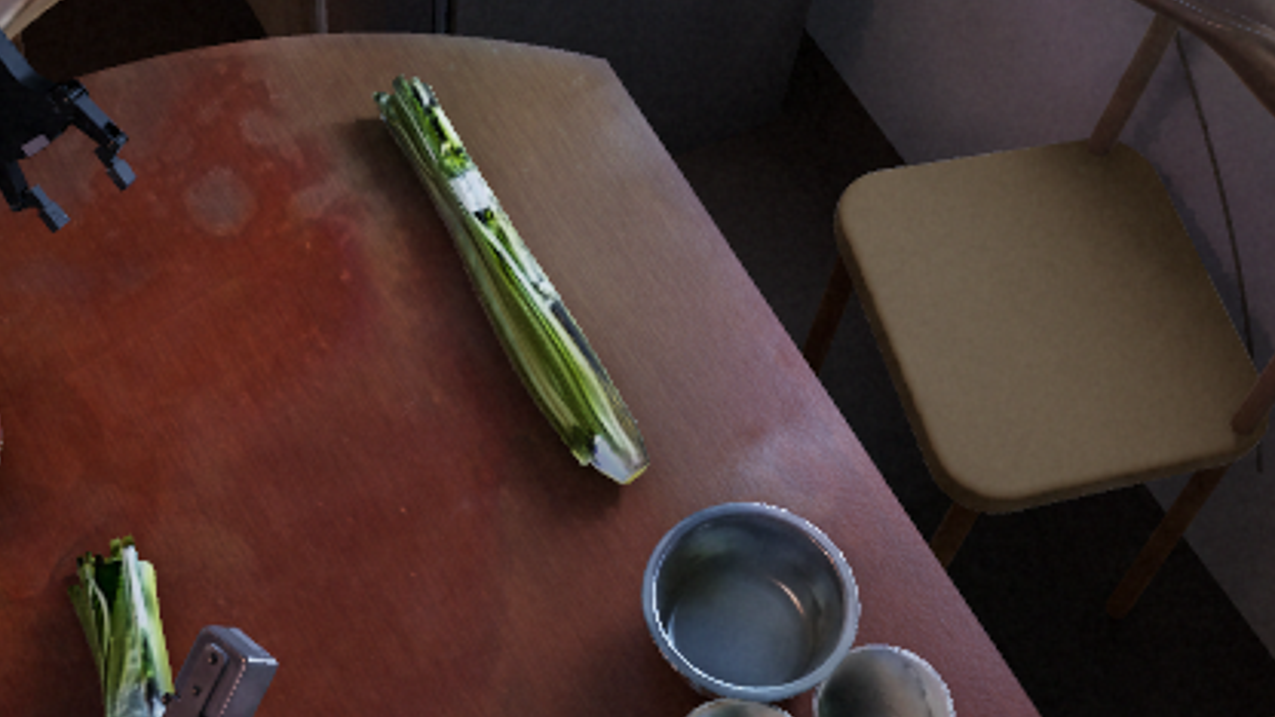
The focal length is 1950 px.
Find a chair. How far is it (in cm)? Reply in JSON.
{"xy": [982, 298], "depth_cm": 215.7}
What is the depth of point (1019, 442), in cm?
207.3
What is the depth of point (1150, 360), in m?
2.161
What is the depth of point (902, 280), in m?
2.148
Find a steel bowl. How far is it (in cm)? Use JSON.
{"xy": [767, 620], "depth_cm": 156.5}
